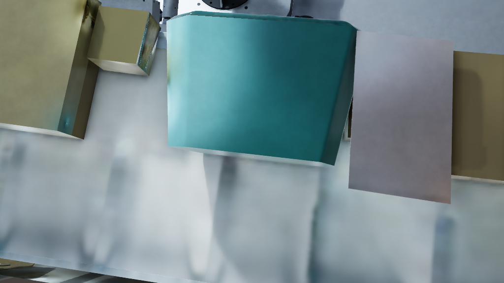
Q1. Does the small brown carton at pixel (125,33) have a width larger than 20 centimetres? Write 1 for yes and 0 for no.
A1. 0

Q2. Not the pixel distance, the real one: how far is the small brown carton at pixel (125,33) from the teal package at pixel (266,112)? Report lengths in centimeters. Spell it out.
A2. twenty-seven centimetres

